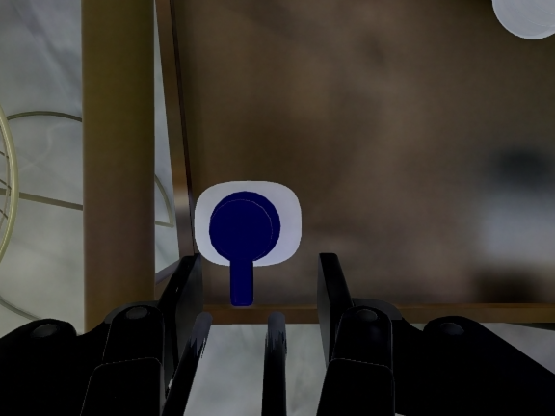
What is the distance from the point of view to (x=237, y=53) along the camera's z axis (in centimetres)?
31.2

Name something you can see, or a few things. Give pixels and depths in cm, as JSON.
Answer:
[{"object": "wire chair", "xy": [1, 119], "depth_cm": 45.6}]

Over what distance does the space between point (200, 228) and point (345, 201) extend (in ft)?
0.486

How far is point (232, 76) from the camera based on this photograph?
311 millimetres

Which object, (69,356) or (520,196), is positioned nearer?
(69,356)

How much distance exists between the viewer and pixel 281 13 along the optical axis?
31.4 cm

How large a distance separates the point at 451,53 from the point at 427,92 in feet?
0.120

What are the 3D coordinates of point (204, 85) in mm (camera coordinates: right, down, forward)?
(-55, -93, 310)

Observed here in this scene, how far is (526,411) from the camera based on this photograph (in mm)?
69

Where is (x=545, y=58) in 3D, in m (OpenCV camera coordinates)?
(0.209, -0.117, 0.317)

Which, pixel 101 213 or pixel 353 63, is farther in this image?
pixel 353 63

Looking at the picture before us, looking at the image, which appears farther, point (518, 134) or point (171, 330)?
point (518, 134)

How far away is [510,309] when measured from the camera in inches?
11.51

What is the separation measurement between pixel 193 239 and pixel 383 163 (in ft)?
0.503

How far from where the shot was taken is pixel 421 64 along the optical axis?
0.315 m

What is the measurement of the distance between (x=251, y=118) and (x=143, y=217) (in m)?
0.167

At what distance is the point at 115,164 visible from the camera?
156mm

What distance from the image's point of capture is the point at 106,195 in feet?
0.513
